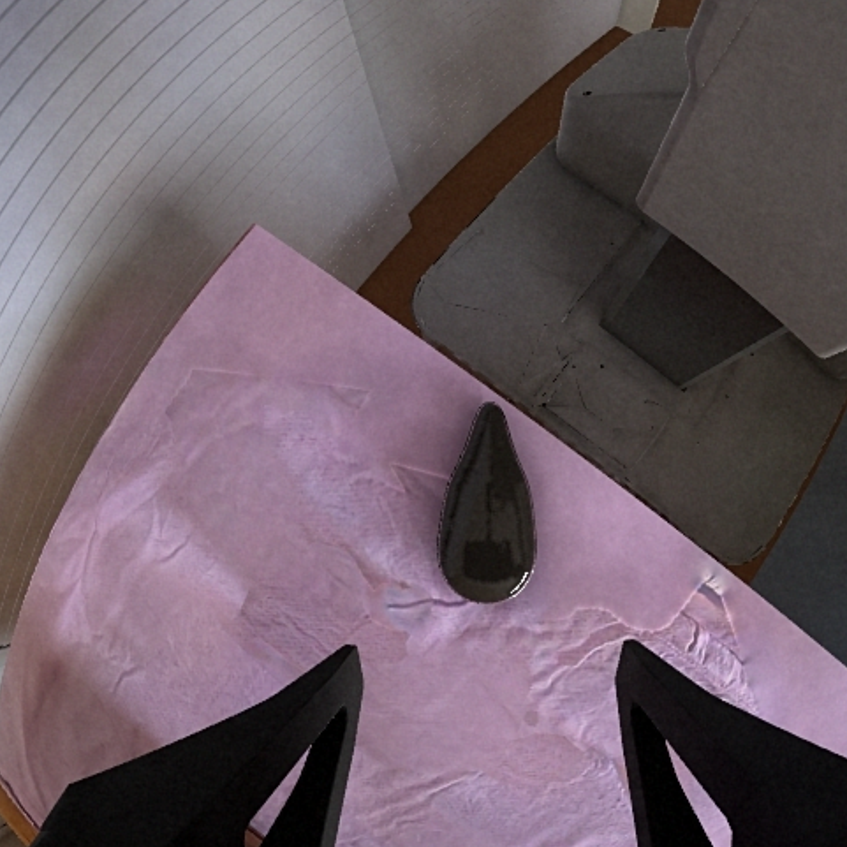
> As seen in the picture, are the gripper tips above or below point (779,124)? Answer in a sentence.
In the picture, the gripper tips are below point (779,124).
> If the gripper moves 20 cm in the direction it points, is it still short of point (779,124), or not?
no
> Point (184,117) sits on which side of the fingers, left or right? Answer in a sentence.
To center on point (184,117), the arm must translate left.
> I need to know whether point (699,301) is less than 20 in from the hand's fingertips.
yes
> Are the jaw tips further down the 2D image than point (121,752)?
No.
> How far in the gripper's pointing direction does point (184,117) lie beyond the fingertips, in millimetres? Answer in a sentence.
Looking down the gripper's axis, the fingertips are behind point (184,117) by 267 mm.
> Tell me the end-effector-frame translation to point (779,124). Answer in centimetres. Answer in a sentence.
In the end effector's own frame, reaching point (779,124) takes a move of 12.2 cm to the right, 16.3 cm up and 10.6 cm forward.
